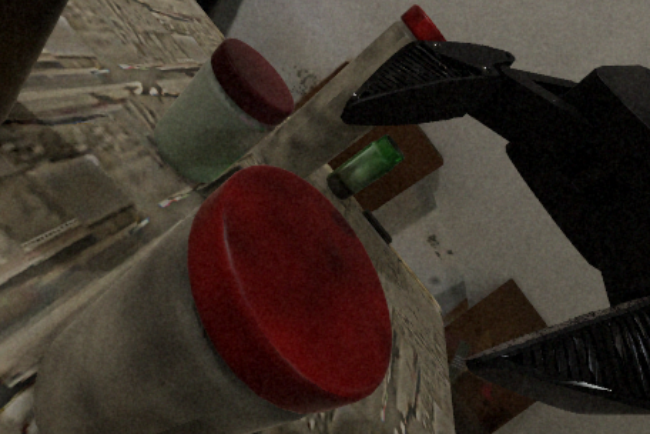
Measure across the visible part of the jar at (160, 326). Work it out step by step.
Actual size ≈ 17.3 cm
Endpoints: (41, 362), (372, 263)
Apparent size = sqrt((372 - 41)^2 + (362 - 263)^2) = 345 px
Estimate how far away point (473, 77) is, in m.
0.150
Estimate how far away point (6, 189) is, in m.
0.230
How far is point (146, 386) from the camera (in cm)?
12.3
